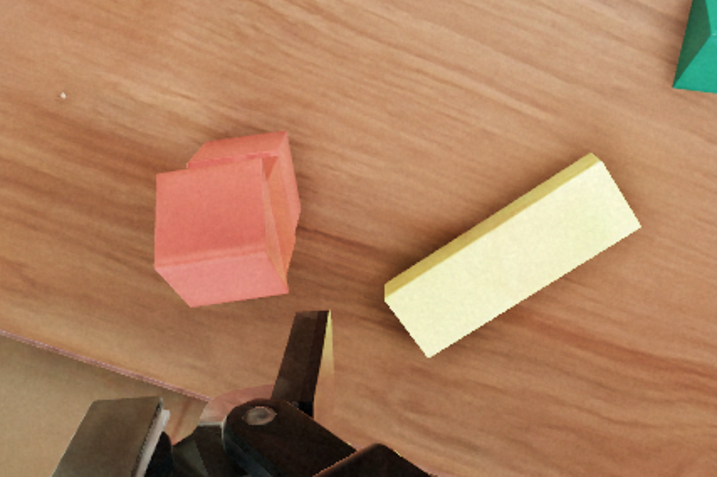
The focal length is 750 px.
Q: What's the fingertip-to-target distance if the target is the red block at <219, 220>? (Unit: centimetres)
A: 8.1 centimetres.
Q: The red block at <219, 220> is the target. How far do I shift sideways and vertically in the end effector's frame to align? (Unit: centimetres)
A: Left: 7.4 centimetres and up: 1.4 centimetres.
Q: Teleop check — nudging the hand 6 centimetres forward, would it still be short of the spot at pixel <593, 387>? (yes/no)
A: Yes.
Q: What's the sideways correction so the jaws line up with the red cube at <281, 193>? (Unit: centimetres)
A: Left: 6.3 centimetres.
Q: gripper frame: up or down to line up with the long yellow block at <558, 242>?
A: Down.
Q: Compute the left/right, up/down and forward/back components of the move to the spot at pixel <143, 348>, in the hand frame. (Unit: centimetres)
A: Left: 12.4 centimetres, down: 6.0 centimetres and forward: 10.2 centimetres.
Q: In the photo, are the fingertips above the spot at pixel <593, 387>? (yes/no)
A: Yes.
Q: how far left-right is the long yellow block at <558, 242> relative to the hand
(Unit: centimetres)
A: Right: 2.9 centimetres.
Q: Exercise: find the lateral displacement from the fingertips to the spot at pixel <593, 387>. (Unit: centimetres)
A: Right: 5.1 centimetres.
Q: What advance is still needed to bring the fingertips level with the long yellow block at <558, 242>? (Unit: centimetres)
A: 9.0 centimetres.
